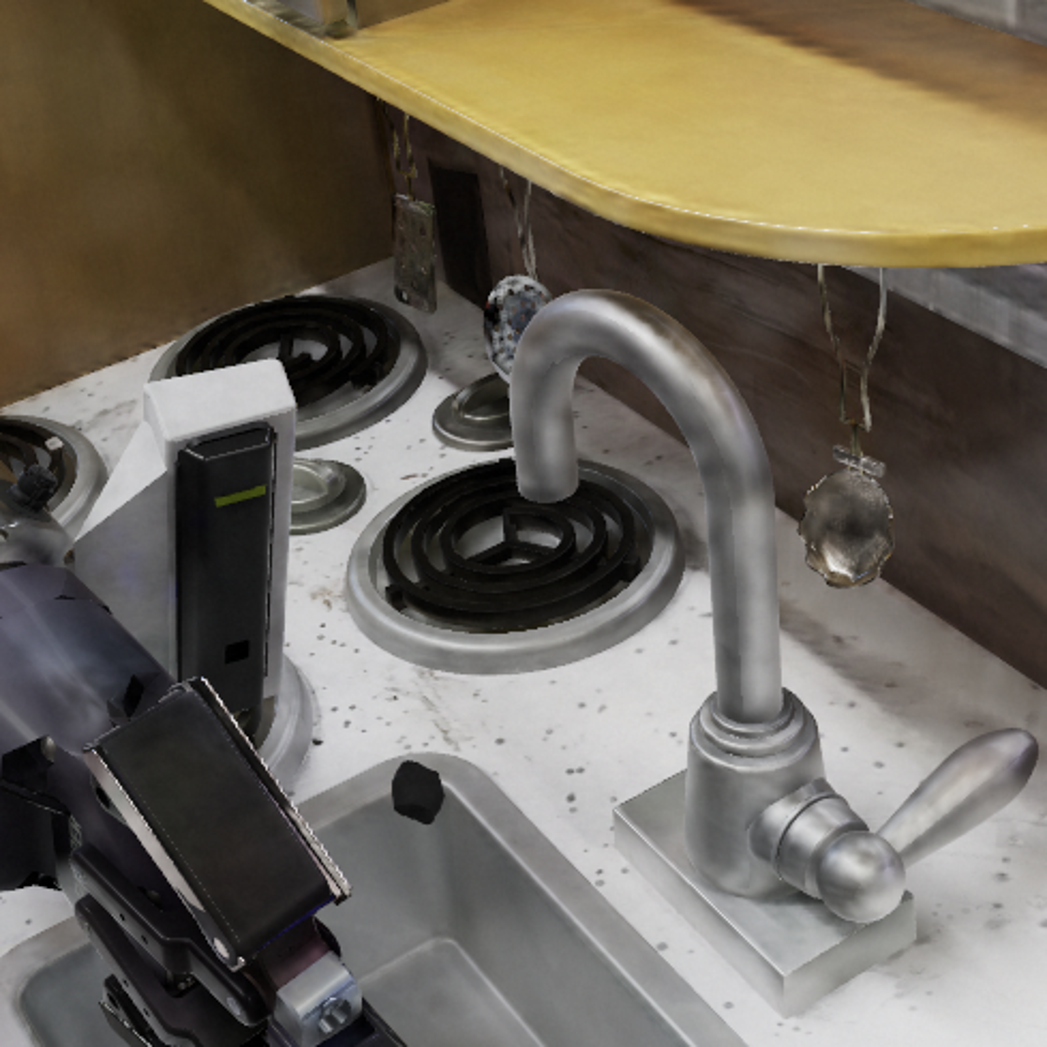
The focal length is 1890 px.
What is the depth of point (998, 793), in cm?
53.9
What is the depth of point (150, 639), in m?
0.550
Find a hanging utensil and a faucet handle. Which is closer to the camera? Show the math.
Hanging utensil: pixel (427, 215), depth ≈ 81.2 cm
Faucet handle: pixel (992, 765), depth ≈ 54.0 cm
Depths: 54.0 < 81.2
Closer to the camera: faucet handle
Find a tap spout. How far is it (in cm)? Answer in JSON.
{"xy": [735, 628], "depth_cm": 52.7}
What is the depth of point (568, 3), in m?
0.575
